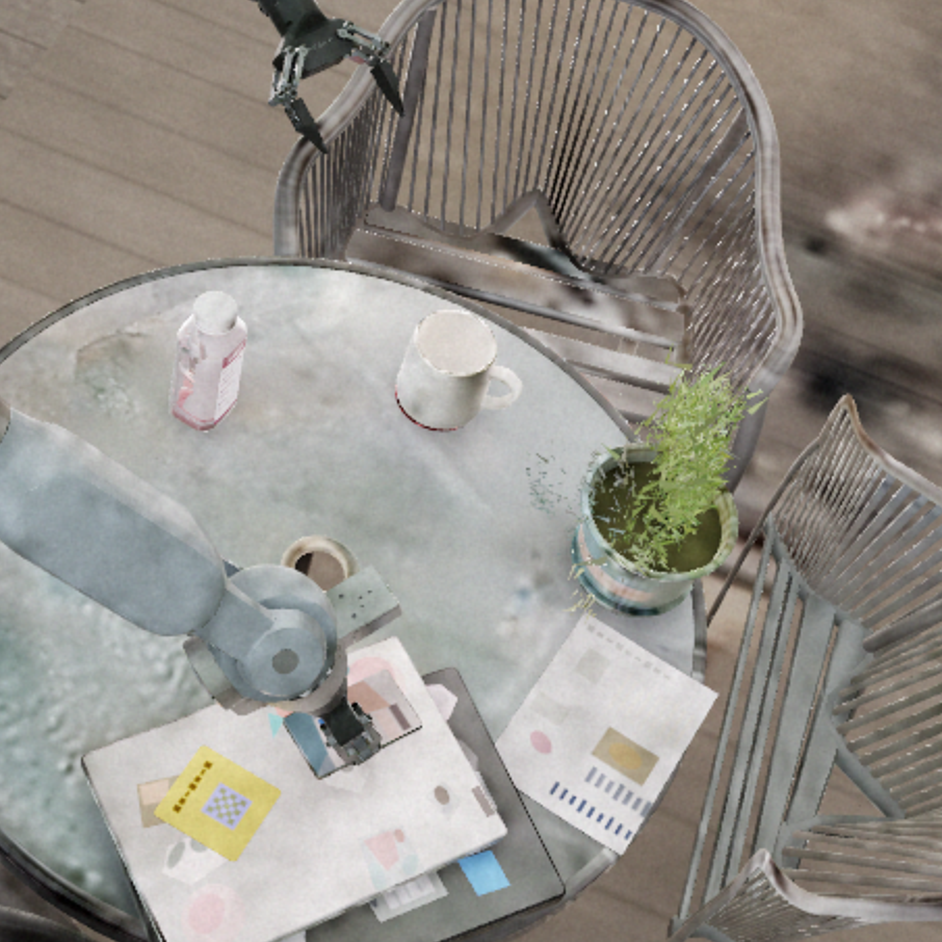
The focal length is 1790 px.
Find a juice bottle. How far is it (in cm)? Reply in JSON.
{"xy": [215, 364], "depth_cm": 170.9}
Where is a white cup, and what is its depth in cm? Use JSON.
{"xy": [464, 342], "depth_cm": 187.5}
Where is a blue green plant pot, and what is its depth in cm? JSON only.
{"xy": [637, 564], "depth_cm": 165.6}
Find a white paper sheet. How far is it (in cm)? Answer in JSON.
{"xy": [604, 762], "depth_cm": 168.5}
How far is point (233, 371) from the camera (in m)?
1.753
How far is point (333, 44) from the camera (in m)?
1.808
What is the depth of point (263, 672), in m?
1.228
